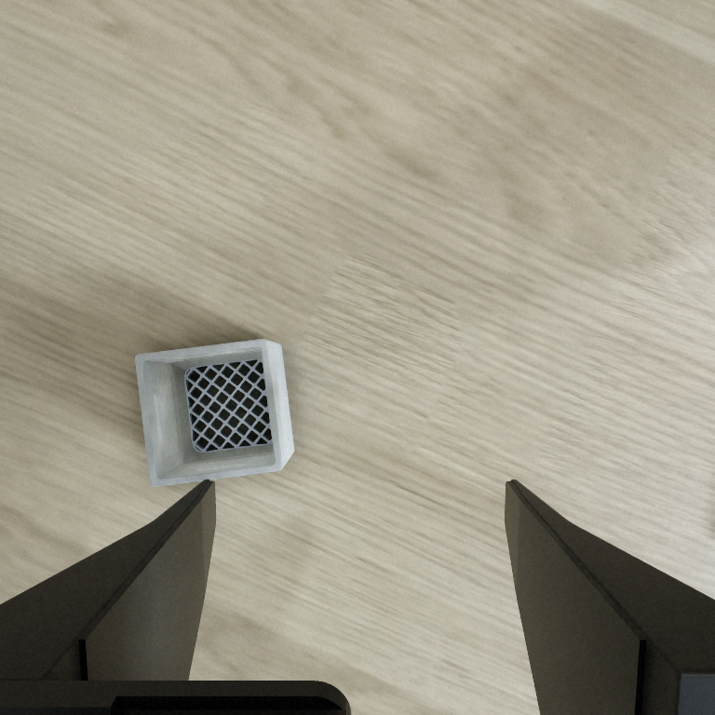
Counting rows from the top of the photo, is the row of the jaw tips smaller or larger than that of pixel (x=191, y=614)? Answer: Smaller.
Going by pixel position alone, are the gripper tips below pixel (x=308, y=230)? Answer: Yes.
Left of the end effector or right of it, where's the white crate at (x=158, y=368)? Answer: Left.
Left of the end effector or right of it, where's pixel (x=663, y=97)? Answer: Right.
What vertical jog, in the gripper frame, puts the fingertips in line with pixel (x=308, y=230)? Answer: 7.2 cm up.
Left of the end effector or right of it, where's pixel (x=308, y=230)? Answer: Left.
